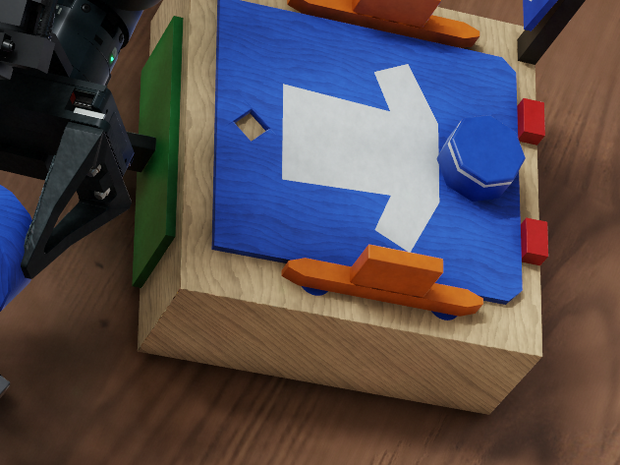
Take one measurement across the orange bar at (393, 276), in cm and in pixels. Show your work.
True size: about 10.4 cm
Edge pixels: (300, 258), (470, 291)
Size in pixels = sqrt((470 - 300)^2 + (291 - 258)^2) = 173 px
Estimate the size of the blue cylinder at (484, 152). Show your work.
True size: about 4.9 cm
Edge pixels: (458, 193), (503, 123)
Size in pixels = sqrt((503 - 458)^2 + (193 - 123)^2) = 83 px
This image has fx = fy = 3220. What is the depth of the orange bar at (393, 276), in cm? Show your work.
Distance from the camera = focal length * true size / size in pixels = 3220 * 10.4 / 173 = 193.6 cm
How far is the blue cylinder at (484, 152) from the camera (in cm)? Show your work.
Distance from the camera = focal length * true size / size in pixels = 3220 * 4.9 / 83 = 190.1 cm
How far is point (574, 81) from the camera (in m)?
2.089
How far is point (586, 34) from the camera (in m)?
2.110
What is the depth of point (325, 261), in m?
1.844
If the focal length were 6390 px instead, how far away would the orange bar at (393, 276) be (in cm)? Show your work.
Distance from the camera = focal length * true size / size in pixels = 6390 * 10.4 / 173 = 384.1 cm
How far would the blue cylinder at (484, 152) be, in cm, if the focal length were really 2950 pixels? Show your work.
Distance from the camera = focal length * true size / size in pixels = 2950 * 4.9 / 83 = 174.2 cm
